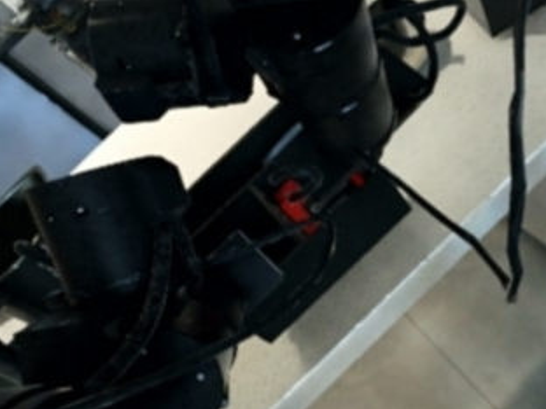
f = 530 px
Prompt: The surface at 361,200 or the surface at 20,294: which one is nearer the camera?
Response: the surface at 361,200

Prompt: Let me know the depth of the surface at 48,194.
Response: 23 centimeters

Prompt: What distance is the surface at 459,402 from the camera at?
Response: 117 centimeters

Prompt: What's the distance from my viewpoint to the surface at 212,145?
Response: 74 centimeters

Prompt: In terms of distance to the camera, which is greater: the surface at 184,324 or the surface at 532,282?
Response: the surface at 532,282

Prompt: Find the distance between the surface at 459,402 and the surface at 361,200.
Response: 98 centimeters

